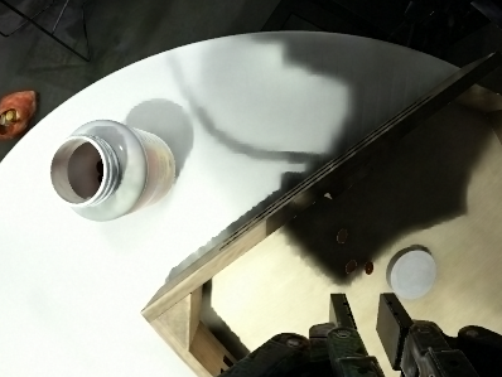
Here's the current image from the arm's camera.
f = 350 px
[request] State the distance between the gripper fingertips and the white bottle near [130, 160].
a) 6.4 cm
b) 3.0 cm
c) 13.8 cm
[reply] c
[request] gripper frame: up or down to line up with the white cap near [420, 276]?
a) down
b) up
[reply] a
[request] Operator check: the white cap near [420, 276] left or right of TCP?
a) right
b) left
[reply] a
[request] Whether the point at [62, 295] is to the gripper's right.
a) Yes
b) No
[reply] b
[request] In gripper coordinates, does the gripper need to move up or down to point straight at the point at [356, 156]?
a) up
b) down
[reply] a
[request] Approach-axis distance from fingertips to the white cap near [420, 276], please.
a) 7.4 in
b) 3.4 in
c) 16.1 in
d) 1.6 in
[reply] b
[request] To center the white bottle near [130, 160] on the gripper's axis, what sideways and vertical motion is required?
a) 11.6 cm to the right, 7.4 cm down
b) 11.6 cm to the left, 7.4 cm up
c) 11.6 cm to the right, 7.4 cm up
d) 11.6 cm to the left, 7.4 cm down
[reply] b
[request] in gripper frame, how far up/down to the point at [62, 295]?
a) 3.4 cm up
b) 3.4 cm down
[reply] b
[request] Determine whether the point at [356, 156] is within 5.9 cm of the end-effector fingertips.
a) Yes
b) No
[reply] b
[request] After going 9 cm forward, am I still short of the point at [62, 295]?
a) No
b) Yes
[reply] a
